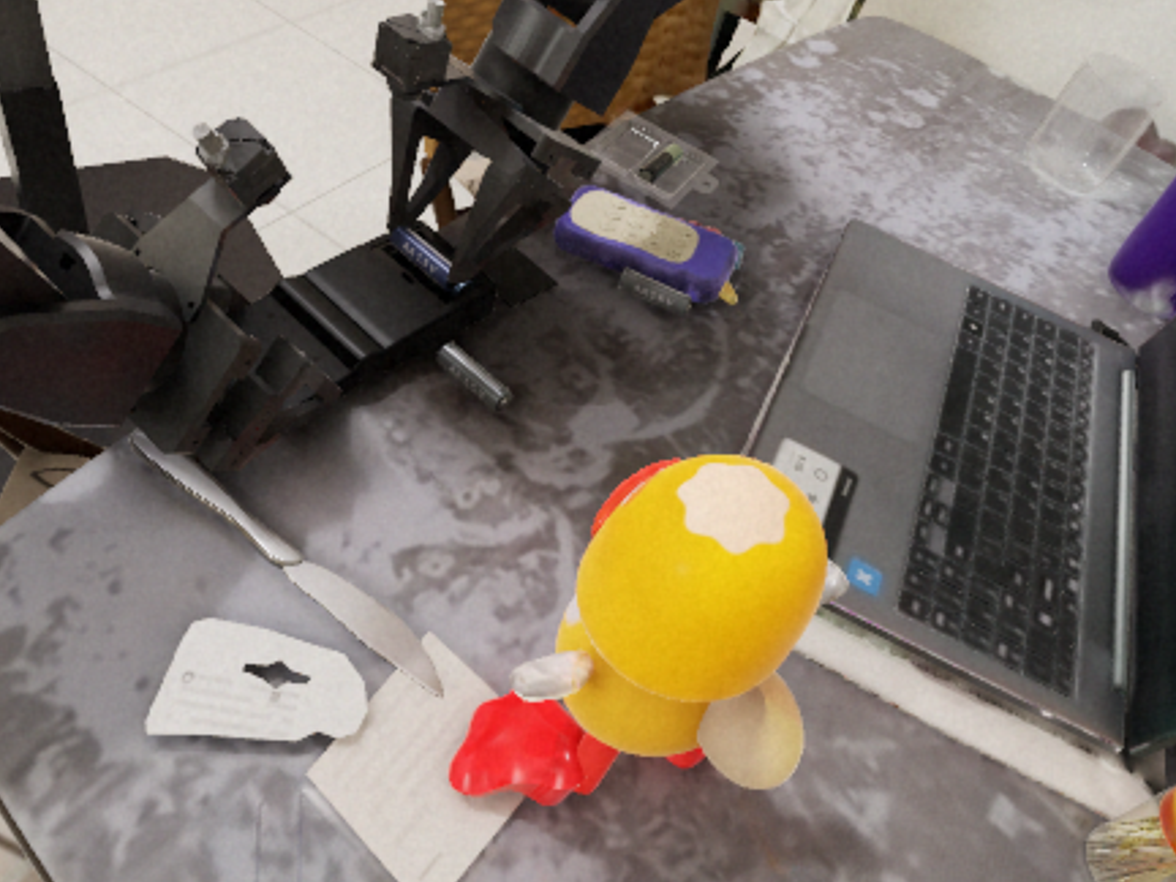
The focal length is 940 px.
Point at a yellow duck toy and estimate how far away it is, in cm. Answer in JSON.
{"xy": [736, 562], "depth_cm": 27.6}
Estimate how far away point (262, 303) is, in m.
0.523
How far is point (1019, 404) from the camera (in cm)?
64.4
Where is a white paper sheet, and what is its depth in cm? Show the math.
Location: (390, 760)
Endpoints: (365, 717), (498, 831)
Apparent span = √((498 - 365)² + (831 - 717)²) = 175 px
Actual span ≈ 7.5 cm
Depth = focal length × actual span / apparent span = 940 × 7.5 / 175 = 40.3 cm
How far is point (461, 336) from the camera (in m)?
0.568
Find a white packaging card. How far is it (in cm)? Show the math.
Location: (243, 700)
Endpoints: (166, 675), (364, 685)
Apparent span = √((364 - 166)² + (685 - 675)²) = 198 px
Actual span ≈ 8.1 cm
Depth = focal length × actual span / apparent span = 940 × 8.1 / 198 = 38.5 cm
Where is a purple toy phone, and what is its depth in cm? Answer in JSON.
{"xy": [600, 232], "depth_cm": 63.0}
